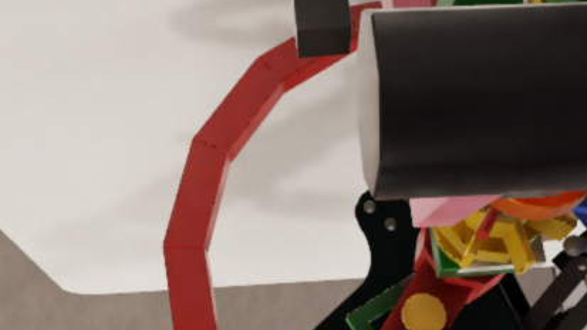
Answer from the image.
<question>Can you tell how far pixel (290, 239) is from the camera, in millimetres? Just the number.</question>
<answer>550</answer>
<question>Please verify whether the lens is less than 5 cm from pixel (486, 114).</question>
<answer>No</answer>
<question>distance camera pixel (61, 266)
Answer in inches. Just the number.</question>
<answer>22.5</answer>
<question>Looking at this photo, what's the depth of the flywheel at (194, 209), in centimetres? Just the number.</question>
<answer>22.3</answer>
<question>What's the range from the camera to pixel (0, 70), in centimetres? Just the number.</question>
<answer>30.3</answer>
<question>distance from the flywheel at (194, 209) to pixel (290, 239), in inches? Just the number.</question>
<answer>13.0</answer>
